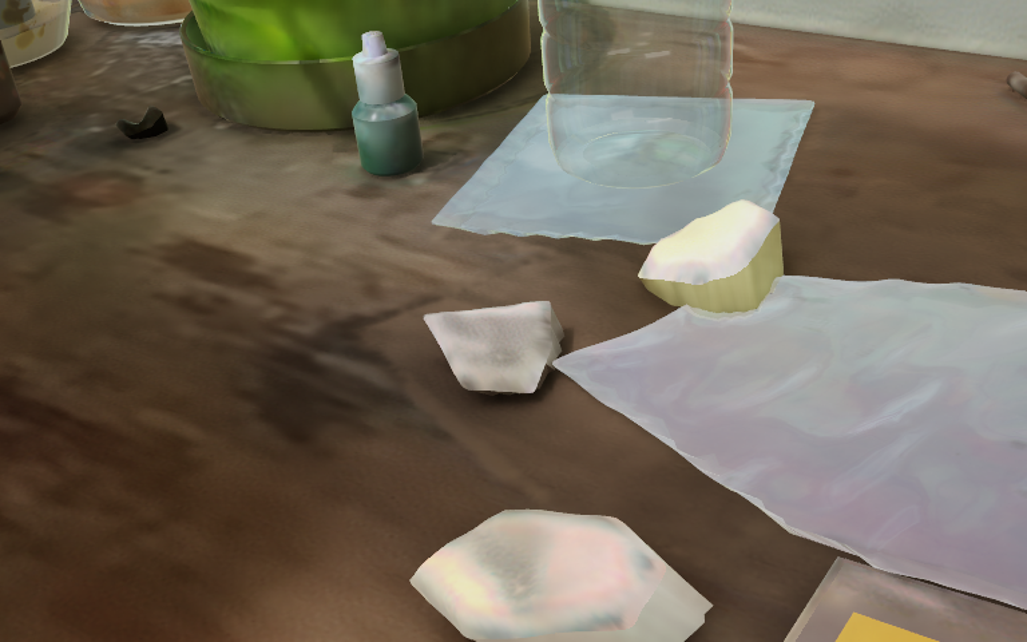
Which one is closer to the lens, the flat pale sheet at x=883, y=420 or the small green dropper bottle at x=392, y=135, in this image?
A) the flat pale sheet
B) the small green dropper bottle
A
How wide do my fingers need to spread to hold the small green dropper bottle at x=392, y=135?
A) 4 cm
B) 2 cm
B
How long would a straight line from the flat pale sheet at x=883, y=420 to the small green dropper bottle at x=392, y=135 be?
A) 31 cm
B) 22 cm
B
